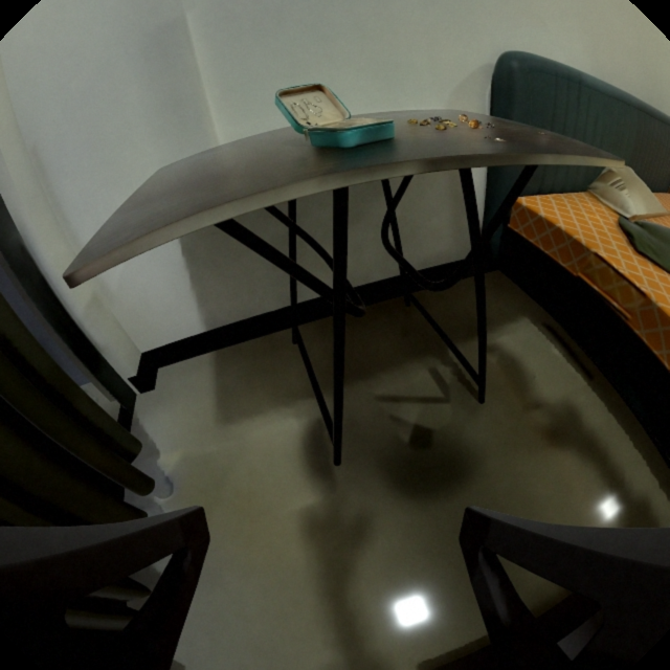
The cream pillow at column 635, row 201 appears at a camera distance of 0.71 m.
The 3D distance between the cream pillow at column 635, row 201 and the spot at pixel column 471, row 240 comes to 1.02 m.
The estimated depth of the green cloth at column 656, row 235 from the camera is 0.59 m.
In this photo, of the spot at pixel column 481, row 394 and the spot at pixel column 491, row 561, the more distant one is the spot at pixel column 481, row 394.
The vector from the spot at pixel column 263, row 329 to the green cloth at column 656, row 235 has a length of 1.55 m.
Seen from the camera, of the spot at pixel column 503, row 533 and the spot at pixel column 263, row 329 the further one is the spot at pixel column 263, row 329.
